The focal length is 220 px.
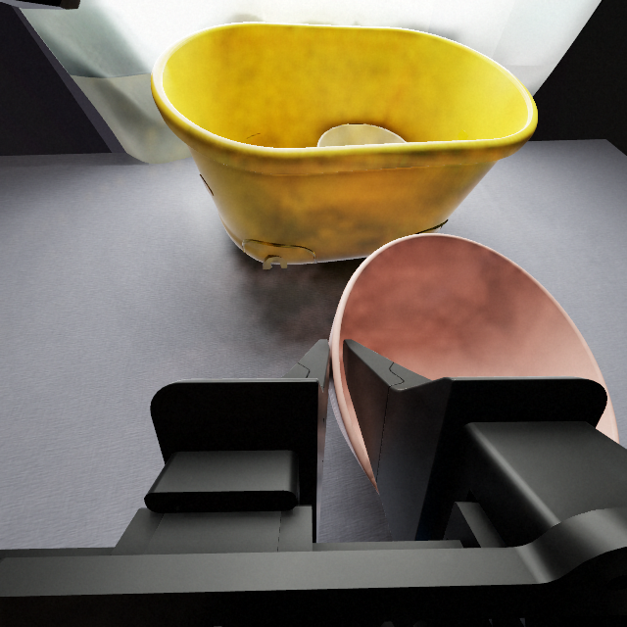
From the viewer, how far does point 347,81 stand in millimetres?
259

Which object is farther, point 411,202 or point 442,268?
point 411,202

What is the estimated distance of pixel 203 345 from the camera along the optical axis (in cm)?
21.9

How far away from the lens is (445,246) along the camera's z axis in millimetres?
135

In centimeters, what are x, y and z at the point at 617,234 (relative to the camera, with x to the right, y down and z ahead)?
(45.0, -11.7, 33.2)

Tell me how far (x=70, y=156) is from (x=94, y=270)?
0.22 m

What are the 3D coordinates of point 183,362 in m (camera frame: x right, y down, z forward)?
(-0.122, 0.046, 0.210)

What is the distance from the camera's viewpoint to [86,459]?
0.17 meters

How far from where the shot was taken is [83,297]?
0.23m

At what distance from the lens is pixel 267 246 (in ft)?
0.70

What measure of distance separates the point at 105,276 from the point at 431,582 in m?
0.33

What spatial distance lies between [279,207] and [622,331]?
1.337 feet

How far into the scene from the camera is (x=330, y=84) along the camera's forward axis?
25.8 centimetres

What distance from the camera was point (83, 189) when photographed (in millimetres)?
294

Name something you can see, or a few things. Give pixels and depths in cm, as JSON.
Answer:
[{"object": "large yellow container", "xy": [347, 209], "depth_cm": 18.1}]

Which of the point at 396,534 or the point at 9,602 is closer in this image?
the point at 9,602

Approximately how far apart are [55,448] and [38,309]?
0.454ft

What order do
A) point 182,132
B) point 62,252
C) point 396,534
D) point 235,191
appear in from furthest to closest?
point 62,252, point 235,191, point 182,132, point 396,534
